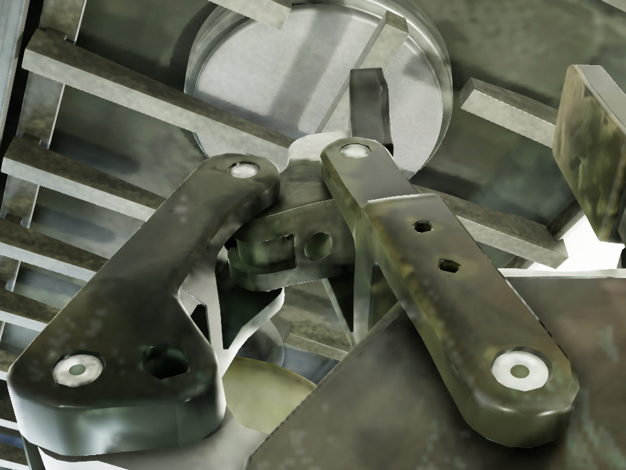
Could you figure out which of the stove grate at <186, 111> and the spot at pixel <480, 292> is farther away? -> the stove grate at <186, 111>
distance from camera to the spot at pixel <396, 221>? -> 101mm
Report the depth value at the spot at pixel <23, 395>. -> 81mm
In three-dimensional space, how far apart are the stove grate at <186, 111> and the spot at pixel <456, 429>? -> 243mm
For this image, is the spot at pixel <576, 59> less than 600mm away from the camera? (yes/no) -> yes
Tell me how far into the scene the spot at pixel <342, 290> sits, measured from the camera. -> 131mm
